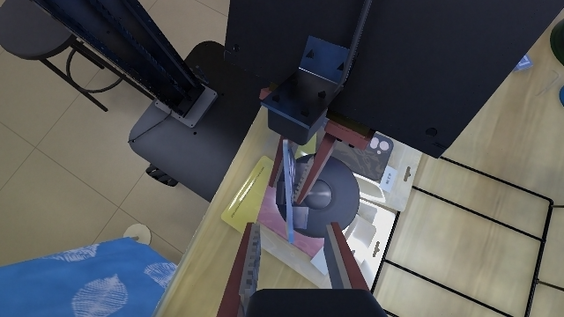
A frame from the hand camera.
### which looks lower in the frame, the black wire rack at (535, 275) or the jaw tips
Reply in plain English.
The black wire rack at (535, 275) is lower in the frame.

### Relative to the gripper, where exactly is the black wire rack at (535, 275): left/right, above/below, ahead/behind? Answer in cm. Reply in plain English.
36.5cm right, 19.2cm down and 14.1cm forward to reach the black wire rack at (535, 275).

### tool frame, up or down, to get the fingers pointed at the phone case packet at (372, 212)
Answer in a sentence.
For pointing at the phone case packet at (372, 212), the required vertical shift in the gripper's frame is down.

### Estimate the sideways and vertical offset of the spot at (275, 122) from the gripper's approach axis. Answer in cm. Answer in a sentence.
The sideways and vertical offset from the gripper's axis to the spot at (275, 122) is 0.9cm left and 6.1cm up.

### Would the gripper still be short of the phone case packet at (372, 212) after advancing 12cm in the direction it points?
Yes.

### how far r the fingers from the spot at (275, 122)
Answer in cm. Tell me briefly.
6.3cm, roughly.

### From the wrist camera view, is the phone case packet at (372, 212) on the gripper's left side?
No.

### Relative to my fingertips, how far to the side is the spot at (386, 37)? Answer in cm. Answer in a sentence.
My estimate is 4.1cm right.

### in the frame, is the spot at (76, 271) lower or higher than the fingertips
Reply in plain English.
In the frame, the spot at (76, 271) appears lower than the fingertips.

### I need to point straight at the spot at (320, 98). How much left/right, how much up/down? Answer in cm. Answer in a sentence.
Adjust 1.3cm right and 7.3cm up.

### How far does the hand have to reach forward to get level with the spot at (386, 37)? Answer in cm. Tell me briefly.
1.4cm.

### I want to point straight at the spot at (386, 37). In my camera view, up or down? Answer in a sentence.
Camera frame says up.

